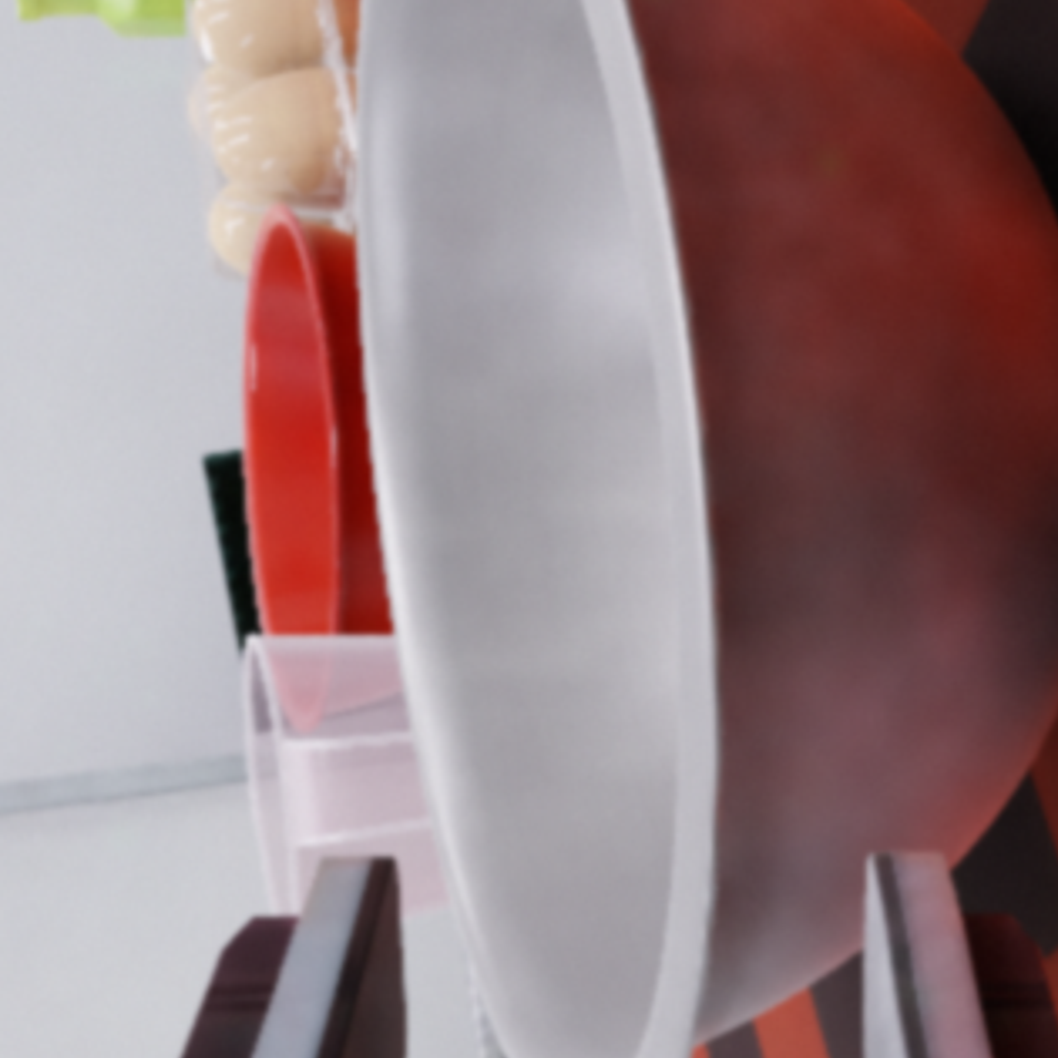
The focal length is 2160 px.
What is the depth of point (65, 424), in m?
1.529
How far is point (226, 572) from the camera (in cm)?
153.1
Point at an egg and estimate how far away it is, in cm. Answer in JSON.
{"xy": [300, 115], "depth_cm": 67.3}
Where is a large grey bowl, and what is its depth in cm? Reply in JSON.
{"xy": [659, 324], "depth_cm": 21.8}
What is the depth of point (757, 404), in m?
0.230
